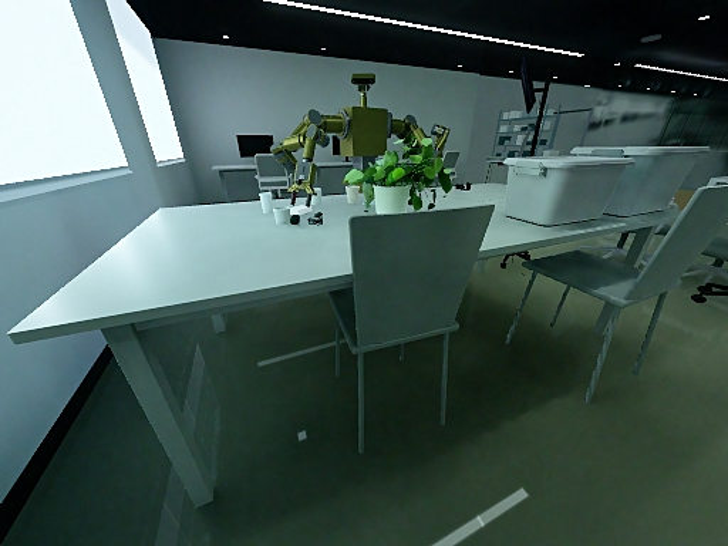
Who's closer to the camera, point (376, 260) or the white storage box seen at (545, 206)?
Answer: Point (376, 260)
What is the Euclidean distance between the white storage box seen at (545, 206) and the potted plant seen at (391, 189)?
Answer: 58.5 cm
I'm trying to figure out if the potted plant seen at (391, 189) or point (303, 130) is closer to the camera. Which?
Answer: The potted plant seen at (391, 189)
Between point (686, 159) and point (424, 221), what's the distance?
Answer: 133.1 cm
Is point (424, 221) at a shallower depth than point (70, 427)?
Answer: Yes
From where the camera sits, does point (322, 231) lie nearer than point (438, 270)?
Answer: No
distance camera point (686, 159)
Answer: 111.3 cm
